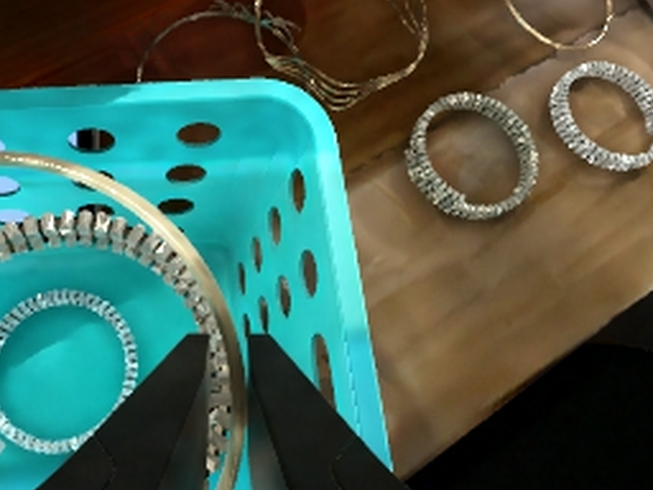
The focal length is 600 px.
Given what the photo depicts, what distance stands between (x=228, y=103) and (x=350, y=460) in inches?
5.20

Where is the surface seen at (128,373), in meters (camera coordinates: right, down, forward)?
(-0.085, 0.052, 0.250)

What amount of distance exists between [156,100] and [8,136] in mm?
49

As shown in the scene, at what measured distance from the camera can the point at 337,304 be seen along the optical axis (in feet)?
0.571

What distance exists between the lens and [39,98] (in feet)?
0.542

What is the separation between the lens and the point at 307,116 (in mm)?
184

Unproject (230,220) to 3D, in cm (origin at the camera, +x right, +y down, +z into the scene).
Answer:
(-4.5, -1.2, 25.9)

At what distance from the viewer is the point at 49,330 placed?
0.256m

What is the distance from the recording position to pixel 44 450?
23.7cm

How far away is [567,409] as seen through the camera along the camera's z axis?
0.562 metres

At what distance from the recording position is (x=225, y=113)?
7.34 inches

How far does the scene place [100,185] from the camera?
0.096 metres
